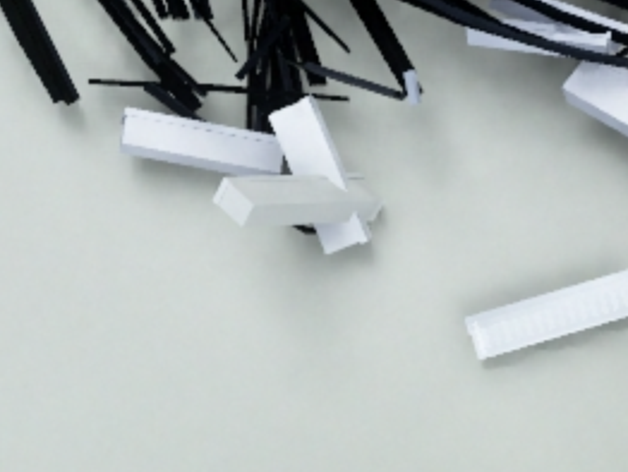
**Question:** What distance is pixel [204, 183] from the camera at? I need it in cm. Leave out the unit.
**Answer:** 66.6

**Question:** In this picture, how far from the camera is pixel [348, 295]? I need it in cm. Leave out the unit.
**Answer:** 66.1

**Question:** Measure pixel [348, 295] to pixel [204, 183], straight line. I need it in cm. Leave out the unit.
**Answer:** 3.3

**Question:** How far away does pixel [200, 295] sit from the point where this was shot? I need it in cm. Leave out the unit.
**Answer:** 66.3

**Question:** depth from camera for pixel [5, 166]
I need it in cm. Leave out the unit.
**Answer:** 66.8

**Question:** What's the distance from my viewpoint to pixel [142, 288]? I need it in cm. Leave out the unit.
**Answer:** 66.4

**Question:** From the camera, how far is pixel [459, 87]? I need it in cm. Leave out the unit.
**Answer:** 66.5

